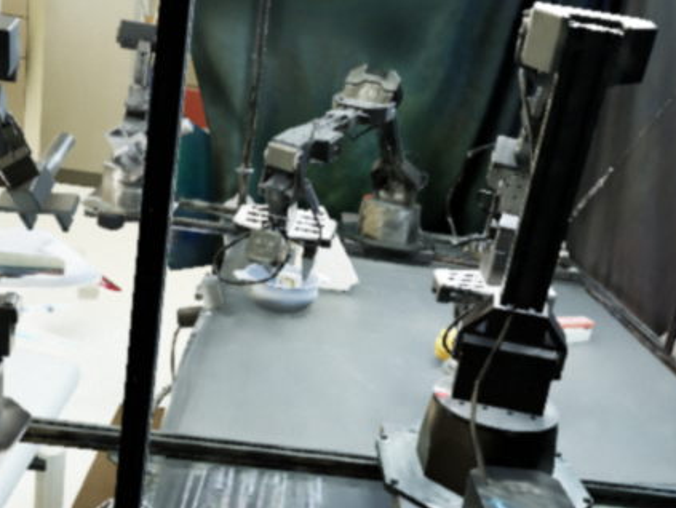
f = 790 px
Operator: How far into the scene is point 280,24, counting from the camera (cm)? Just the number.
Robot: 169
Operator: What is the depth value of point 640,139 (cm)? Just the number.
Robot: 152
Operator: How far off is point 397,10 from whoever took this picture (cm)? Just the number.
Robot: 172
